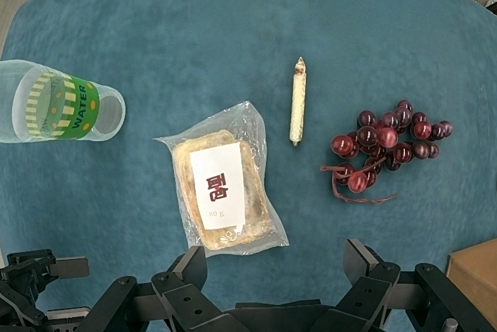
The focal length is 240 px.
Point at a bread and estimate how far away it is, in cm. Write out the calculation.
Location: (210, 192)
Edge pixels: (204, 119), (248, 254)
Apparent size = sqrt((248 - 204)^2 + (254 - 119)^2) = 142 px
True size: about 13.6 cm
Depth = focal length * true size / apparent size = 240 * 13.6 / 142 = 23.0 cm
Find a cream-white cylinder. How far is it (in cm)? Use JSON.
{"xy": [299, 87], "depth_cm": 22.5}
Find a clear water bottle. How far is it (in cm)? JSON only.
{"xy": [48, 103], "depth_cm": 11.6}
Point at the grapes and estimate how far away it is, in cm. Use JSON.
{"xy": [376, 151], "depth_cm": 23.2}
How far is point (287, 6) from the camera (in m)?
0.217
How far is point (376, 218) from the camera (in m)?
0.266
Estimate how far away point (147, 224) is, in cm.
27.0
